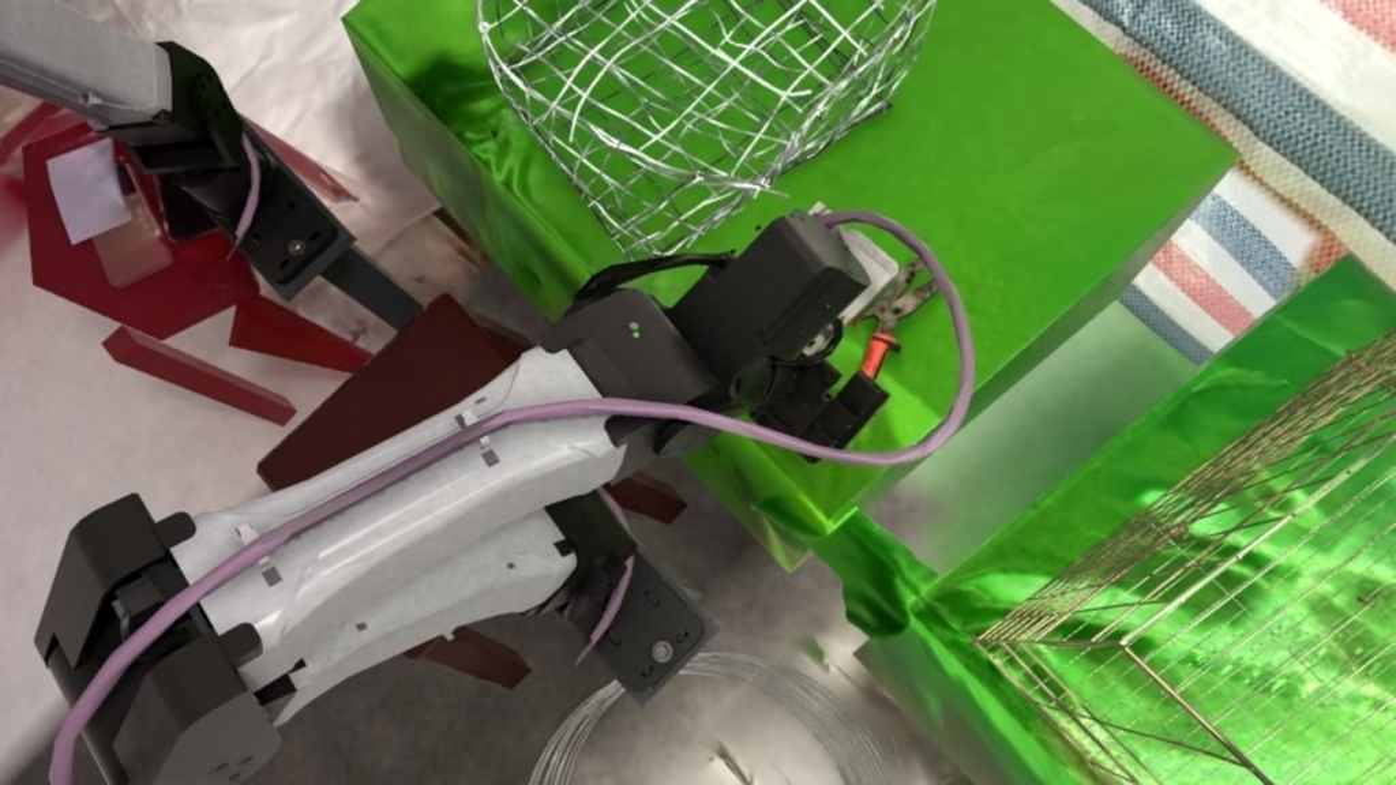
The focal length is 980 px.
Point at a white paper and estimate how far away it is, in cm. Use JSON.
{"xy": [93, 205], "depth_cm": 104.4}
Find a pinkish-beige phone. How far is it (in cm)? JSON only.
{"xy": [135, 262], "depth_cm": 102.3}
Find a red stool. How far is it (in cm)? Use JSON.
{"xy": [187, 299], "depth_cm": 101.6}
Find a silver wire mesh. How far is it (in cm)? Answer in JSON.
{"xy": [757, 186], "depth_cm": 60.7}
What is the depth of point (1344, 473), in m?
0.333
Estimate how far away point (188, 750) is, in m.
0.357
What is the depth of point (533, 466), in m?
0.420
